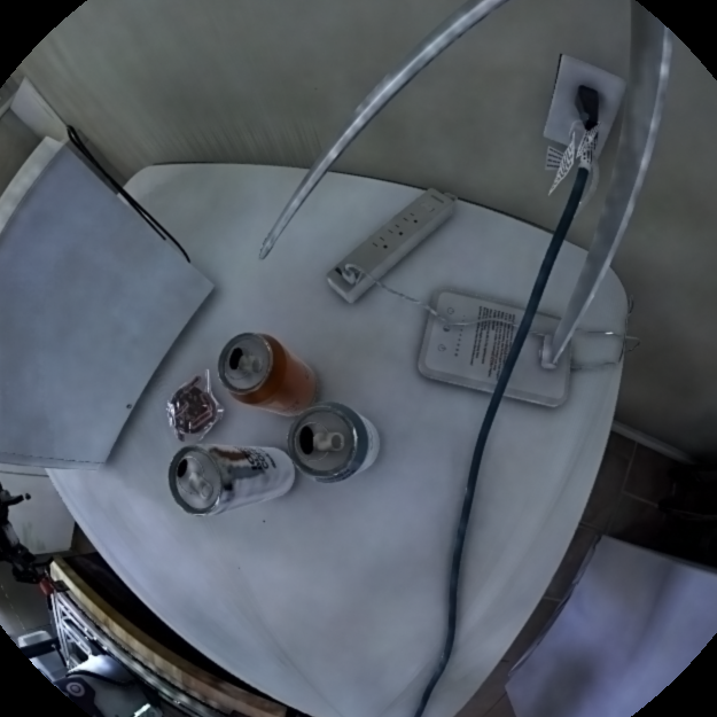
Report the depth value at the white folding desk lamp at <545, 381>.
30.3 centimeters
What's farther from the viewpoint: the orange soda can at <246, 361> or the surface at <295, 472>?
the surface at <295, 472>
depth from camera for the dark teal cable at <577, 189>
17.0 centimeters
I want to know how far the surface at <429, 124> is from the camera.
31.0 centimeters
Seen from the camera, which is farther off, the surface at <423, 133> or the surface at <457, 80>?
the surface at <423, 133>
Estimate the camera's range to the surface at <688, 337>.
34.7 centimeters
